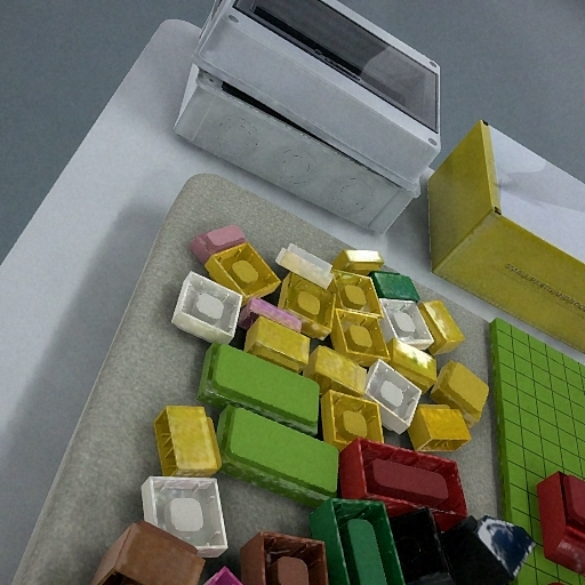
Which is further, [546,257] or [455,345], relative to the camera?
[546,257]

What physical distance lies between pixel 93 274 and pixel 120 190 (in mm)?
83

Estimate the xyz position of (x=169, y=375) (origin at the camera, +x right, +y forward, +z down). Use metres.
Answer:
(-0.061, 0.383, 0.041)

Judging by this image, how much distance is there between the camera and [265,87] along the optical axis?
1.836 feet

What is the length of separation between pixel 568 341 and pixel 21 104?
1356 millimetres

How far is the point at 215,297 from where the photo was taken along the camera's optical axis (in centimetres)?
42.3

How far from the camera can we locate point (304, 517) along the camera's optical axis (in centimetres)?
37.1

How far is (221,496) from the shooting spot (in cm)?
35.5

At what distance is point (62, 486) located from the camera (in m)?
0.322

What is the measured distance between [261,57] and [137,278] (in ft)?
0.607

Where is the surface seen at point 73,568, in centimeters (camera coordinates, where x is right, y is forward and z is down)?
(-8.5, 30.1, 10.8)

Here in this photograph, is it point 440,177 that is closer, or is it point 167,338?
point 167,338

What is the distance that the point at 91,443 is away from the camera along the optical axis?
0.338m

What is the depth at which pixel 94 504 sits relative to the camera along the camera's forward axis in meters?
0.321

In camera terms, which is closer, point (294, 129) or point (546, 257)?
point (294, 129)

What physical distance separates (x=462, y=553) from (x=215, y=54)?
1.208 feet

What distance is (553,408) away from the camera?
20.44 inches

